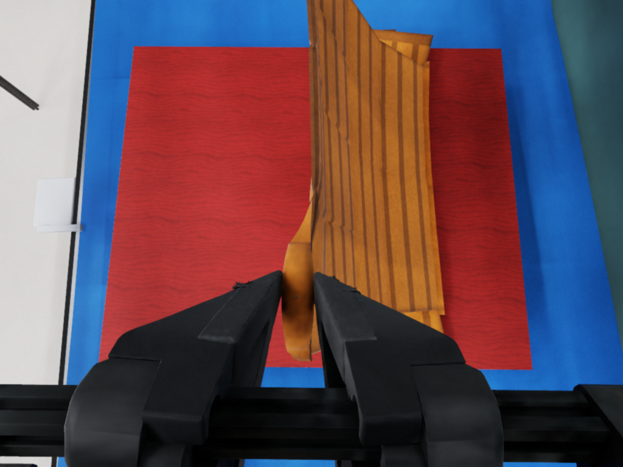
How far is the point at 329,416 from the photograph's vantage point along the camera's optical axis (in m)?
0.079

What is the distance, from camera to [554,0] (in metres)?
0.589

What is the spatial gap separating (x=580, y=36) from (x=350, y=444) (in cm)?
68.6

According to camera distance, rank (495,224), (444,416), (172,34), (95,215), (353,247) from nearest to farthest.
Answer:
1. (444,416)
2. (353,247)
3. (495,224)
4. (95,215)
5. (172,34)

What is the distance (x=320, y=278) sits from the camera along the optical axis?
0.148m

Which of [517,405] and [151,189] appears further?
[151,189]

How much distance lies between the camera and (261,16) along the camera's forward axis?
597mm

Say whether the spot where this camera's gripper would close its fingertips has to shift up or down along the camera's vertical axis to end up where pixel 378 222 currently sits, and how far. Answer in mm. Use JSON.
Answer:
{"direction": "up", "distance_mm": 31}

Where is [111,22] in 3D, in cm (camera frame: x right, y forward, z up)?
(-30.4, 59.6, 32.1)

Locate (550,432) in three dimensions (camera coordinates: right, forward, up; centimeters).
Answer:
(4.7, 7.7, -3.9)

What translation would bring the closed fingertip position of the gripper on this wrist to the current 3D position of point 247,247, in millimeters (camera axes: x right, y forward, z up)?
(-68, 289, 5)

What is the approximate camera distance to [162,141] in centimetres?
47.8

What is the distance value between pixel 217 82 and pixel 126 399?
484 millimetres

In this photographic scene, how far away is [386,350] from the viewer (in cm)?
8.4

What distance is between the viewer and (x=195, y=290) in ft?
1.451

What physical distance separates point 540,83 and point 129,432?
673 mm

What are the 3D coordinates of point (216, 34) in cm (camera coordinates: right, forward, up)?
(-14.3, 59.1, 29.9)

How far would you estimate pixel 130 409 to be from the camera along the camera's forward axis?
7.0 cm

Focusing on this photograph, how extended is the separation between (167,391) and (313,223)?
114mm

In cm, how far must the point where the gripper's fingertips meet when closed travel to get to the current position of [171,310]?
32.0

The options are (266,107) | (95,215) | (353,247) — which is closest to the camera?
(353,247)

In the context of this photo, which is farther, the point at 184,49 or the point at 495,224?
the point at 184,49

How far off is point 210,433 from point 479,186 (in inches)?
17.91

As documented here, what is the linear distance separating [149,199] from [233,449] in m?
0.430

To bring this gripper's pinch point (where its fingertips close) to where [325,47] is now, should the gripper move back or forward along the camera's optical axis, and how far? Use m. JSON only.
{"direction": "forward", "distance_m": 0.124}

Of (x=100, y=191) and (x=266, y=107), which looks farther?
(x=100, y=191)

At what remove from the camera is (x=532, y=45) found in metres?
0.586
